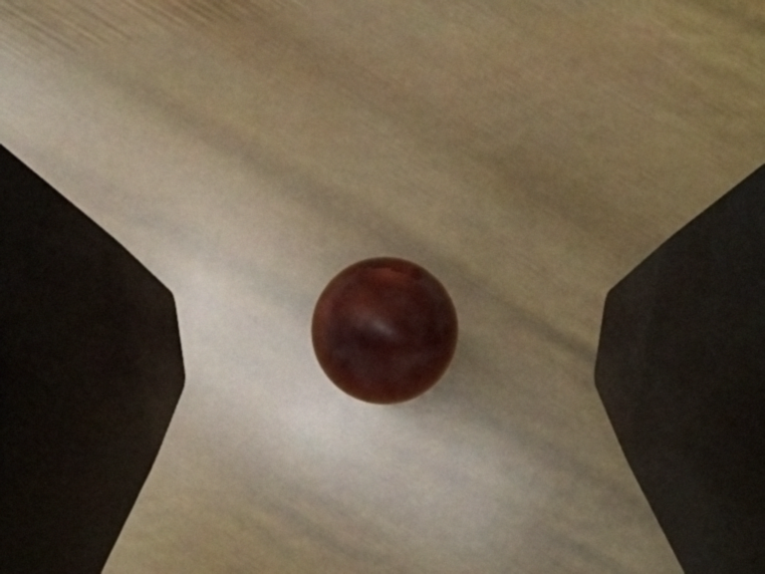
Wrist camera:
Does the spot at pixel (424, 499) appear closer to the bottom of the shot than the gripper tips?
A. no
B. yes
B

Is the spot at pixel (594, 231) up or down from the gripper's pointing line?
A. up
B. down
B

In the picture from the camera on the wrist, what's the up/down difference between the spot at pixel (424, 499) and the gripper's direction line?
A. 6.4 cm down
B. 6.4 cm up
A

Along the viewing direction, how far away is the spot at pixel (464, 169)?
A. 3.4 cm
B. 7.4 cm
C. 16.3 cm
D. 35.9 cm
C

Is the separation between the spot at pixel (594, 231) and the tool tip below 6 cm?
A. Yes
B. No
B

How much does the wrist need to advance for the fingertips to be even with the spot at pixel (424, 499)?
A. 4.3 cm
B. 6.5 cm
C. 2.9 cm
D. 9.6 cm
A

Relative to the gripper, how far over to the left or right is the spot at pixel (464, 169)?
1.6 cm right

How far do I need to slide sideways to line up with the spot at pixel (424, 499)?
0.8 cm right

